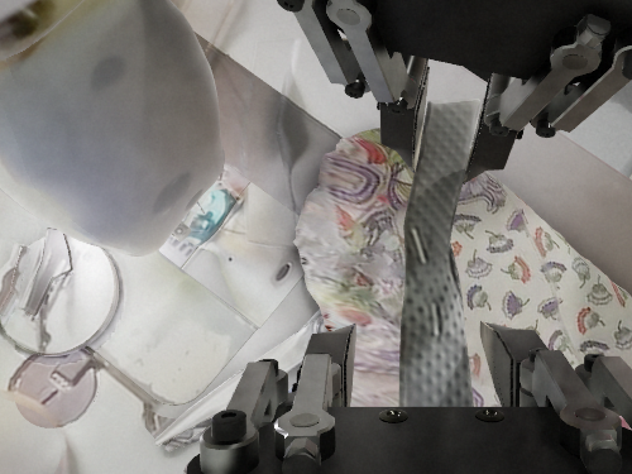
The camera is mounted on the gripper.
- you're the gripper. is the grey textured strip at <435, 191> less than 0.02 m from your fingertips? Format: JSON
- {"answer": false}
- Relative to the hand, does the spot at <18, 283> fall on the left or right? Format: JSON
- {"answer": "left"}
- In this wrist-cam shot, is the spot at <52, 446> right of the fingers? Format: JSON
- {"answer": false}
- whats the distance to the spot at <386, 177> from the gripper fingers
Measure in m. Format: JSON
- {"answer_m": 0.142}
